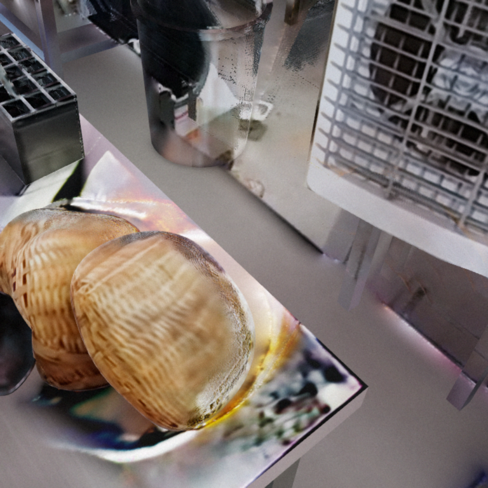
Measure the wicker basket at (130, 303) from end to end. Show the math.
Actual size: about 17.5 cm
Edge pixels: (101, 244), (228, 403)
Apparent size = sqrt((228 - 101)^2 + (403 - 244)^2) = 203 px
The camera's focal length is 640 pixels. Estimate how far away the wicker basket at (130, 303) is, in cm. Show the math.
Distance from the camera = focal length * actual size / apparent size = 640 * 17.5 / 203 = 55.2 cm
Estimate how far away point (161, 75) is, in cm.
180.5
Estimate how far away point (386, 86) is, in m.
1.054
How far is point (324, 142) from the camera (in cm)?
120.8
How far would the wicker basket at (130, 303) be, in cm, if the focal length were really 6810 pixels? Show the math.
Distance from the camera = focal length * actual size / apparent size = 6810 * 17.5 / 203 = 587.1 cm
